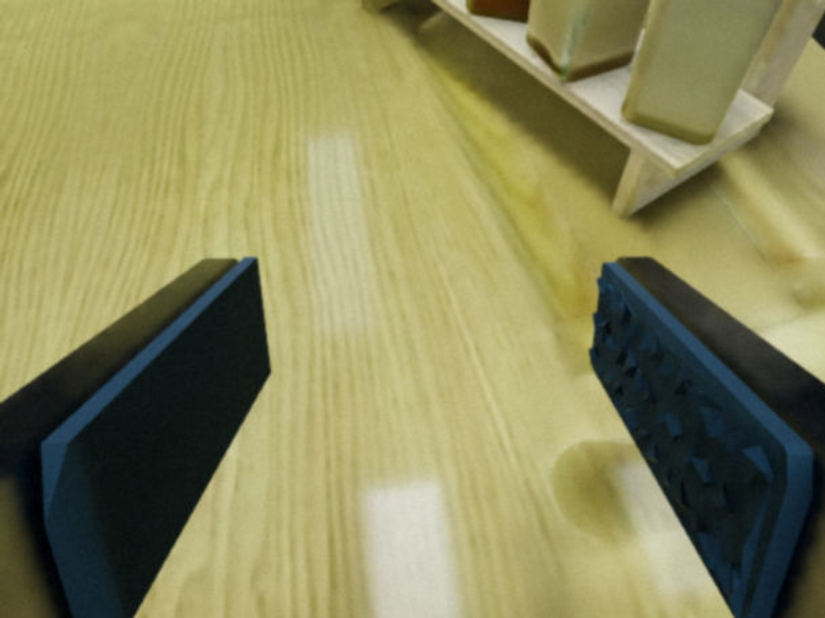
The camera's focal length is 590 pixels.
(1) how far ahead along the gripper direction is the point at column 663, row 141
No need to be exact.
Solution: approximately 19 cm
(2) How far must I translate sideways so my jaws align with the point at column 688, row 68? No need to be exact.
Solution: 10 cm to the right
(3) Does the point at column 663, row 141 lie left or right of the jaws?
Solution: right
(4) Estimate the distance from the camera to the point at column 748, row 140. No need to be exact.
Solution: approximately 34 cm
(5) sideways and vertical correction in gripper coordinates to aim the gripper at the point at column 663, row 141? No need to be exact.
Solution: 10 cm to the right, then 1 cm up
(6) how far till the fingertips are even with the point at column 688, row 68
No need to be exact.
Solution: approximately 17 cm
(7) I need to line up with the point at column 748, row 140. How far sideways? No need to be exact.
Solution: 18 cm to the right
